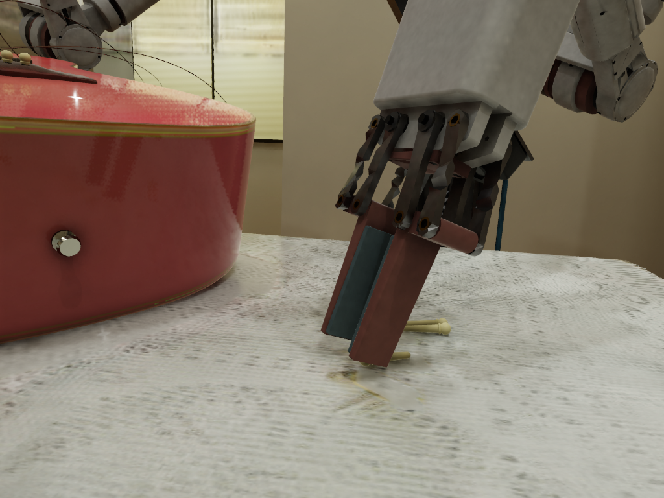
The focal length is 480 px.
<question>Would you say the cream bridge pin seen at (430, 329) or the spot at (421, 84) is farther from the camera?</question>
<answer>cream bridge pin seen at (430, 329)</answer>
<question>In the actual world, the cream bridge pin seen at (430, 329) is how far from the spot at (421, 84), in cm? Number only.</question>
<answer>14.2</answer>
<question>How distant is the spot at (188, 318) from the spot at (90, 48), in cm? Number only.</question>
<answer>57.4</answer>
